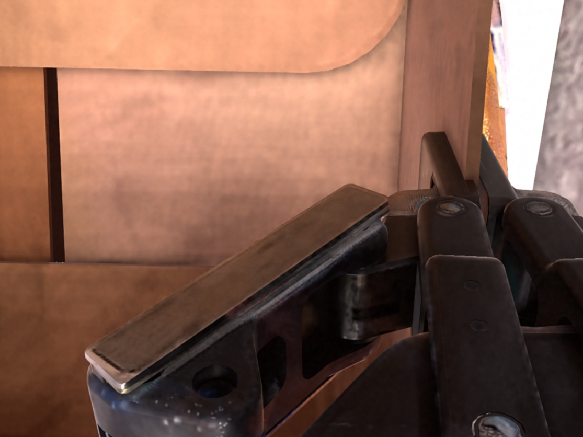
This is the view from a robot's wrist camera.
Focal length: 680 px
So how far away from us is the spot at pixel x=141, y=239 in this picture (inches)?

10.0in.

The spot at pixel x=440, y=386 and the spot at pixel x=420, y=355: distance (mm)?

13mm.

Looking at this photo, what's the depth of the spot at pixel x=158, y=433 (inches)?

3.4in.

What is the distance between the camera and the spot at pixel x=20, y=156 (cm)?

25.0cm.

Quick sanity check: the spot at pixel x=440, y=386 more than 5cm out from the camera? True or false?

True.

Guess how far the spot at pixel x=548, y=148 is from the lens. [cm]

42.5cm.

